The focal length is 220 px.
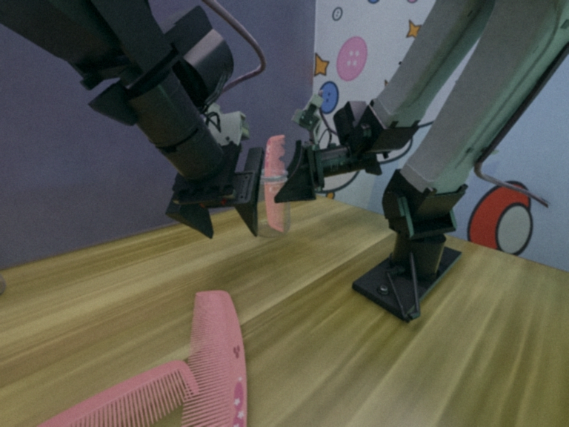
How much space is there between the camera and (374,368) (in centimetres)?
21.9

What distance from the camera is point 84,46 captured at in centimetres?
14.9

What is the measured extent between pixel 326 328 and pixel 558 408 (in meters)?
0.20

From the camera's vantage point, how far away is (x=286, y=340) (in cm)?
24.7

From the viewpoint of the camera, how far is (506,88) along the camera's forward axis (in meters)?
0.20

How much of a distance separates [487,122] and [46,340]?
526mm

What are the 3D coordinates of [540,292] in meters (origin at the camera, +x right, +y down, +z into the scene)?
(0.356, 0.110, 0.309)

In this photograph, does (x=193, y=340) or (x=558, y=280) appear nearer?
(x=193, y=340)

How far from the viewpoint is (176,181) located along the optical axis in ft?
0.90

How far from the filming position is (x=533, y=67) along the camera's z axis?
0.605ft

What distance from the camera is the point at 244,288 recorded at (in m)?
0.33

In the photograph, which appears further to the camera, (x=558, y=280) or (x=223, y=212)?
(x=223, y=212)

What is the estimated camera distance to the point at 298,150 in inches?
18.70

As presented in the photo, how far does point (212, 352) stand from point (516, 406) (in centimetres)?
27.4

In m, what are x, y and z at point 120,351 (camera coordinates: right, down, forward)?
(-0.177, 0.148, 0.239)

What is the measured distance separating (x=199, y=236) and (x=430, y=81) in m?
0.47

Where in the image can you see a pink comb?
[237,373]

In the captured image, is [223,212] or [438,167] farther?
[223,212]
